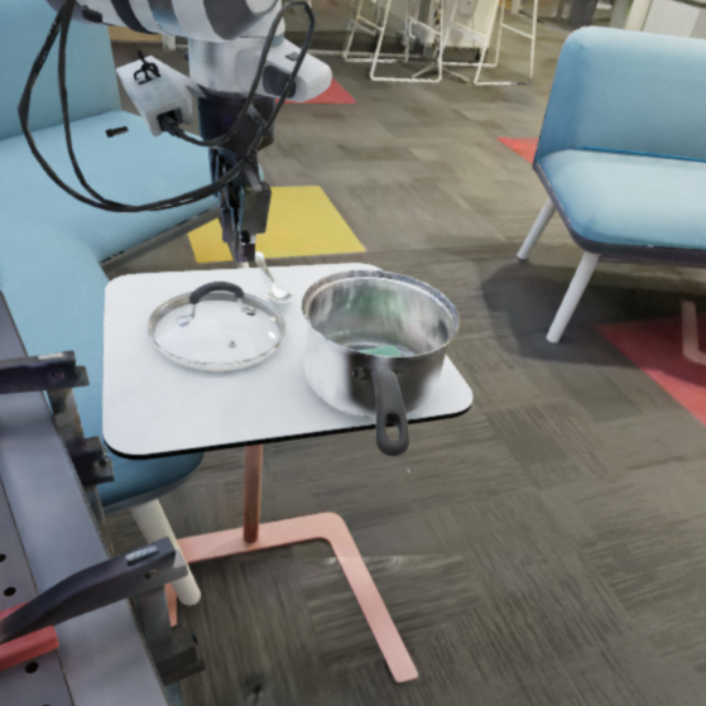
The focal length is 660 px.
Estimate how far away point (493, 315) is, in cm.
215.9
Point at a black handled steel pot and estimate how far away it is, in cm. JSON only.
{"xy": [411, 311], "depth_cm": 80.6}
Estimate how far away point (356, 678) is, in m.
1.15
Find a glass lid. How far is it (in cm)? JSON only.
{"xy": [196, 327], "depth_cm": 78.3}
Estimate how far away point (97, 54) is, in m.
1.81
